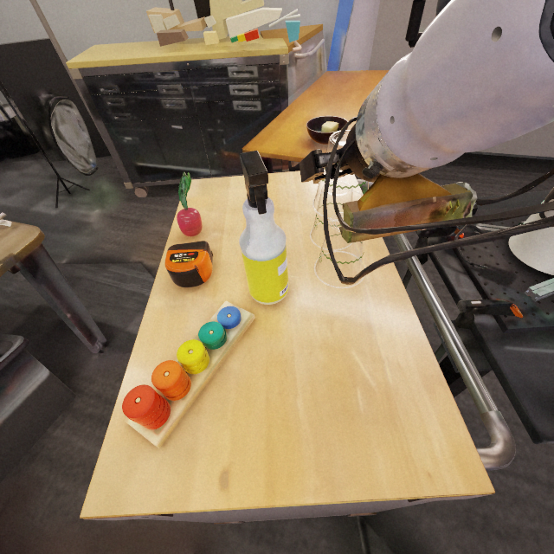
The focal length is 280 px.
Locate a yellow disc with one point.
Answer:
[181, 357]

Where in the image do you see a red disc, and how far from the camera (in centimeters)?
[145, 409], 32.1 centimeters

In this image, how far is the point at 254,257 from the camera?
397mm

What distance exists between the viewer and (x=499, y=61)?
127 mm

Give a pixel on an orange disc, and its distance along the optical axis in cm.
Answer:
(161, 382), 35.2 cm

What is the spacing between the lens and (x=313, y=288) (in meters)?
0.501

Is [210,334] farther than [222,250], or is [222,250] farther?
[222,250]

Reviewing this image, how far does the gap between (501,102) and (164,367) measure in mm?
394

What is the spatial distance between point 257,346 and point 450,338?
1.002 feet

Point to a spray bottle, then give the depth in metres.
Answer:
(261,247), 0.387 metres

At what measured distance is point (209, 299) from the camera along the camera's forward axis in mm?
501

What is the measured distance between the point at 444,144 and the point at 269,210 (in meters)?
0.212

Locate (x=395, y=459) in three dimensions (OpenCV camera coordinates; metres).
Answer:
(0.136, 0.210, 0.328)

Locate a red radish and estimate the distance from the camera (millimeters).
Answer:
(191, 219), 586 millimeters

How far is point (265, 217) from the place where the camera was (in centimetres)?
36.2

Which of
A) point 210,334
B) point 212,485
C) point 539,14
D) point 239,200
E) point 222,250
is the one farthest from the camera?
point 239,200

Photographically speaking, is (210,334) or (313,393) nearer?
(313,393)

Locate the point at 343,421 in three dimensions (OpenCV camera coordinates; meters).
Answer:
(0.083, 0.182, 0.358)

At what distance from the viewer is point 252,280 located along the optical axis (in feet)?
1.446

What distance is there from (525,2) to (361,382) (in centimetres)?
37.5

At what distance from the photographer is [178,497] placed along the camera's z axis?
31.8cm

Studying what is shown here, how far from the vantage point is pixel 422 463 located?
0.324 metres
